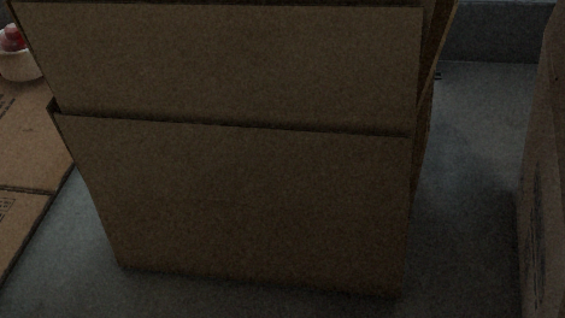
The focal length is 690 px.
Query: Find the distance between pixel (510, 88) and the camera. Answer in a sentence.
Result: Pixel (510, 88) sits about 100.8 cm away.
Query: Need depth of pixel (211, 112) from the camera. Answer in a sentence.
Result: That's 62.5 cm.
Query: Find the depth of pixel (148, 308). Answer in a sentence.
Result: Its depth is about 78.2 cm.
